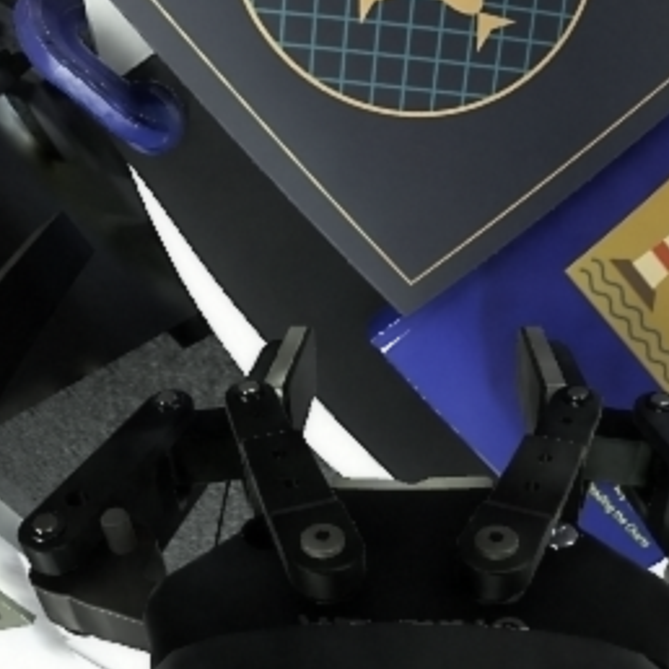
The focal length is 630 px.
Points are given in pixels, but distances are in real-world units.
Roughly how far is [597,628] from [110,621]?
0.08m

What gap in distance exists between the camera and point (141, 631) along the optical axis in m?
0.10

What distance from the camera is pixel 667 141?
0.21 metres

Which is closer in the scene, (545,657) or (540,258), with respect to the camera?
(545,657)

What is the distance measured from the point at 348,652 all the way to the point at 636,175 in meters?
0.21

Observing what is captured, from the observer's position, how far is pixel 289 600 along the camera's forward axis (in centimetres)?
9.3

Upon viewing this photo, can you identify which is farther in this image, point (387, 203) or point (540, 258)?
point (540, 258)

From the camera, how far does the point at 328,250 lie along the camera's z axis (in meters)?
0.28

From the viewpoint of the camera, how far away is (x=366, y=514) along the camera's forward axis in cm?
11.2

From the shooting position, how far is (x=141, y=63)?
9.05 inches

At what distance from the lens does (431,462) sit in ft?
1.18

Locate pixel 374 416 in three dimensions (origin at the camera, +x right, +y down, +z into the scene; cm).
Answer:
(2.1, 4.4, 33.7)

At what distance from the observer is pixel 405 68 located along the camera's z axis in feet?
0.61

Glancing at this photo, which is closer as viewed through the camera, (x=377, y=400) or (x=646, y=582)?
(x=646, y=582)

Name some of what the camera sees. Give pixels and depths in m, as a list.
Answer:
- blue clamp [58,24]: 0.220 m

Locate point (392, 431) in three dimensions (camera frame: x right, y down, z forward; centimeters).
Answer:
(3.1, 5.4, 34.4)

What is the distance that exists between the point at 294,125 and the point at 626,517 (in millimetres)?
225

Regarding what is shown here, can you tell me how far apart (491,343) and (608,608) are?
6.77 inches
